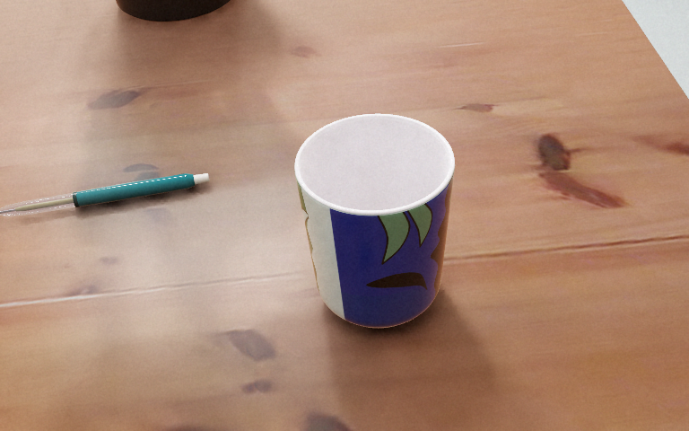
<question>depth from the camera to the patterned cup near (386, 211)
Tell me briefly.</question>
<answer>Around 37 cm.</answer>
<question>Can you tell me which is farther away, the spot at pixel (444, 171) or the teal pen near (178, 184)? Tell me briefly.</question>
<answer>The teal pen near (178, 184), it's more distant.</answer>
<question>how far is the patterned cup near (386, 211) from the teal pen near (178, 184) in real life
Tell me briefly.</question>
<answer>Close to 22 cm.</answer>
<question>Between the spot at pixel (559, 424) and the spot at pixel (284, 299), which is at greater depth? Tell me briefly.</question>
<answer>The spot at pixel (284, 299), by depth.</answer>
